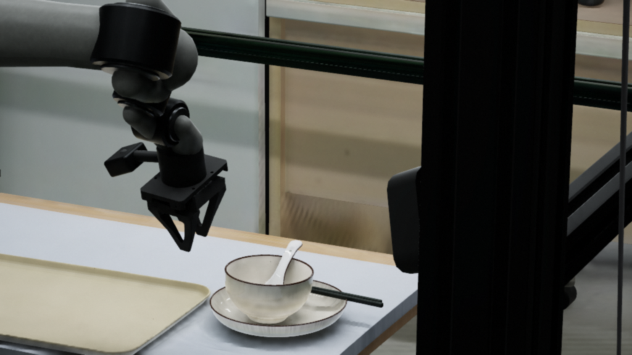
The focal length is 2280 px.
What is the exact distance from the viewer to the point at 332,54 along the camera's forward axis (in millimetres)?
3968

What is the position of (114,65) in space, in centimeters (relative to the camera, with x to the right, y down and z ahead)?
(-21.0, -11.7, 236.8)

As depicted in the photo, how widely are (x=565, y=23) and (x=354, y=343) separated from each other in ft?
4.714

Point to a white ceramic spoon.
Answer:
[289,253]

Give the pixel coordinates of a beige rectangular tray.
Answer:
(86, 323)

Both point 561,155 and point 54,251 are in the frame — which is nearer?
point 561,155

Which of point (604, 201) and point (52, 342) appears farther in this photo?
point (52, 342)

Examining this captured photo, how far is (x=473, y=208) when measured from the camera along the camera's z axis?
152.2cm

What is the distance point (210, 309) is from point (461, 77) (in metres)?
1.576

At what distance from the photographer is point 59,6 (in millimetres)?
2412

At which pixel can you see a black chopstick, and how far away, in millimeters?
(350, 299), 2983 millimeters

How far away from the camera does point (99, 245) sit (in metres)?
3.281

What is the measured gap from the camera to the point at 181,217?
2779mm

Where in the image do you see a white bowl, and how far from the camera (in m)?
(252, 277), 3.025 m

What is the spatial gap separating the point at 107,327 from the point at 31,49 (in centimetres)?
64.5

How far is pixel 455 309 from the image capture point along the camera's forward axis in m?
1.549

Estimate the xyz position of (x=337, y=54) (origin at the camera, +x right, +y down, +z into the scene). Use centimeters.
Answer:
(3.7, -21.5, 396.5)

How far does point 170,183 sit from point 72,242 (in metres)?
0.553

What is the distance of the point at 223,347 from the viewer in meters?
2.907

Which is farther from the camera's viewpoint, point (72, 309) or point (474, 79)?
point (72, 309)

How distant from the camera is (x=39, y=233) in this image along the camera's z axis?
3.332 metres
